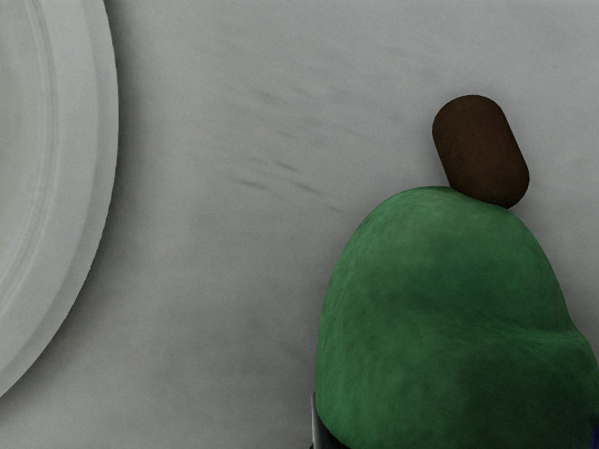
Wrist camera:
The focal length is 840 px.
- pixel 235,309 depth beyond the green pear toy at 436,342: 62 millimeters
- distance the green pear toy at 436,342 to pixel 235,309: 72 millimeters
- pixel 47,317 depth (from camera): 179 millimeters
